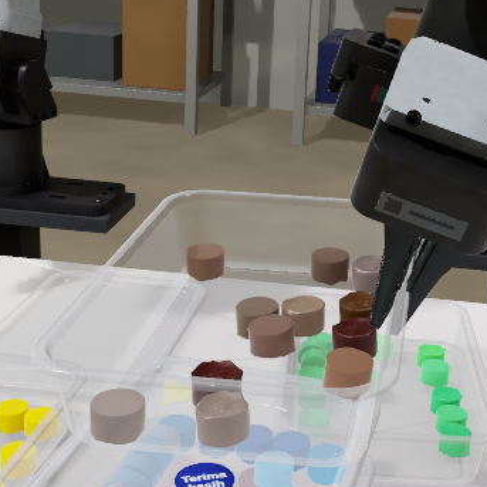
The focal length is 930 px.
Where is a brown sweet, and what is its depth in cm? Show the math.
Position in the image: (263, 342)
Edge pixels: (249, 338), (293, 334)
Apparent size = √((293 − 249)² + (338 − 334)²) = 44 px
Real size ≈ 1.7 cm
Depth = focal length × real size ÷ apparent size = 930 × 1.7 ÷ 44 = 35.9 cm
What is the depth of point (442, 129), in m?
0.249
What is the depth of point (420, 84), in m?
0.262
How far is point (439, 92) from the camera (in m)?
0.261
